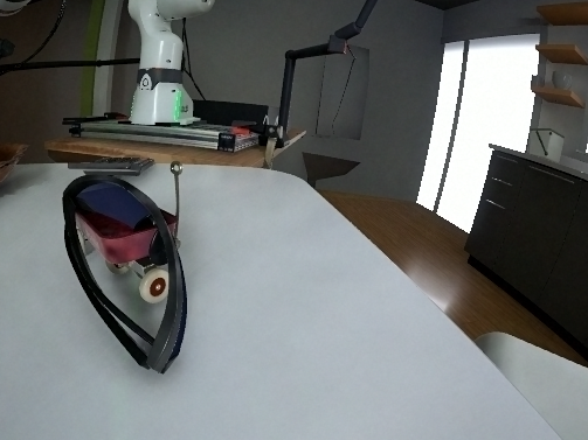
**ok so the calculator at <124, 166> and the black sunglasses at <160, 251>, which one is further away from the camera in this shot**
the calculator

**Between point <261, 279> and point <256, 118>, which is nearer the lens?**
point <261, 279>

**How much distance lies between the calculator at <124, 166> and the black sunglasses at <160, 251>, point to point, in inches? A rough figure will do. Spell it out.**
ten inches

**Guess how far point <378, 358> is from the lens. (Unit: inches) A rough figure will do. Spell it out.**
five inches

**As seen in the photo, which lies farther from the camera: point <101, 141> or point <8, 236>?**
point <101, 141>

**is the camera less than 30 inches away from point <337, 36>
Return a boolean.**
true

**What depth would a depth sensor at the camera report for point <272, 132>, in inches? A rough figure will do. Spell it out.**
twenty-four inches

